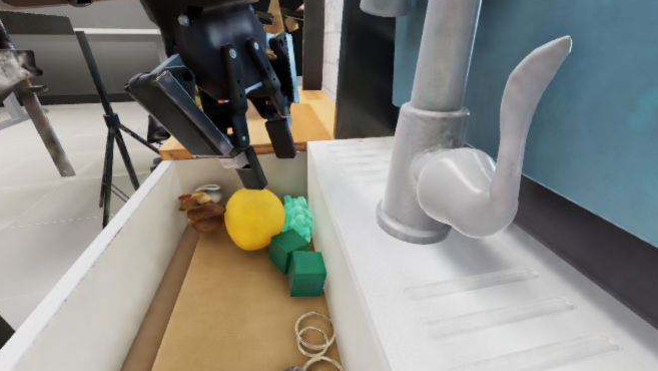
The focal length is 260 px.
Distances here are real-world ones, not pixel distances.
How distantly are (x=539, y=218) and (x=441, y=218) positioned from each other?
8.2 cm

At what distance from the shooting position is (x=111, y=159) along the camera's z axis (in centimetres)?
83.7

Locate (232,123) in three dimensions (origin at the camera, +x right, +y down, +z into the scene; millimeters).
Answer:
(-66, -43, 178)

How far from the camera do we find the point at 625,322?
119mm

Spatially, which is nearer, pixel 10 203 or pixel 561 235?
pixel 561 235

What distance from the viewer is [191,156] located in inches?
11.50

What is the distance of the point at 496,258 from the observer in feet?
0.495

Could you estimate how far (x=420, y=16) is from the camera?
0.635 ft

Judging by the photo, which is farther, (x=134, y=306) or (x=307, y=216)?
(x=307, y=216)

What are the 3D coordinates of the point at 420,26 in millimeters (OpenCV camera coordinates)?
(68, -120, 196)

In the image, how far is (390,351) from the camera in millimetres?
106

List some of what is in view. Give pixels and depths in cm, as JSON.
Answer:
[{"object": "yellow orange round toy", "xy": [241, 224], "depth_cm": 25.6}, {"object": "green block", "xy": [284, 239], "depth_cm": 27.3}, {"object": "brown toy", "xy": [197, 200], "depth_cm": 27.5}, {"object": "tap lever", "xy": [522, 88], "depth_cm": 8.9}, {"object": "grey faucet", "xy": [413, 201], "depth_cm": 15.2}]

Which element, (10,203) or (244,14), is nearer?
(244,14)

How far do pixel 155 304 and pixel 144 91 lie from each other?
17.8cm

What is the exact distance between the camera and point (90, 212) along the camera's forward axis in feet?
3.738

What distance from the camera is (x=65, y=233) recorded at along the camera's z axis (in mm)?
1018

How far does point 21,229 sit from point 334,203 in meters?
1.498

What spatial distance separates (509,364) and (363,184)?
14.5cm
